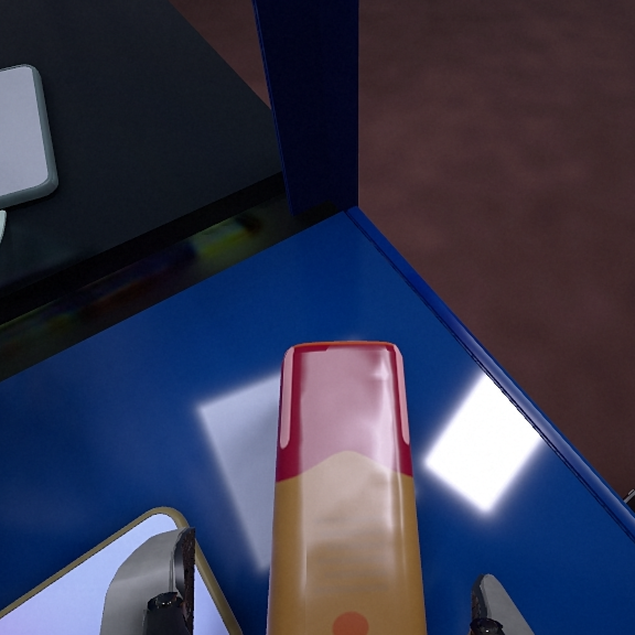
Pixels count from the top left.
Forward gap along the approach axis between gripper tips and the phone at (8, 149)? In centimetres, please. -> about 14.0 cm
Tell me the sideways distance I'd have to cover to line up with the spot at (32, 185). In centimetres, please. -> 21.1 cm to the left
Please state the horizontal and vertical adjustment that aligns the gripper's axis with the phone at (8, 149). In centimetres, please. -> 24.2 cm to the left, then 22.9 cm up
Tell me which way, left or right, the TCP should go for the spot at (47, 601). -> left
what depth is the spot at (32, 185) at
In centimetres, please. -> about 30.7 cm
up or down in the cam view to aim at the spot at (47, 601) -> down
